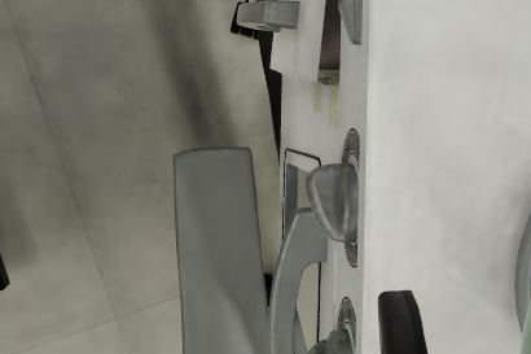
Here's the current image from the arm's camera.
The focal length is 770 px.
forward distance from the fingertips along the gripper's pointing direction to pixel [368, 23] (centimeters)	13
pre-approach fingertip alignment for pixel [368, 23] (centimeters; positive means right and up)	(-2, 6)
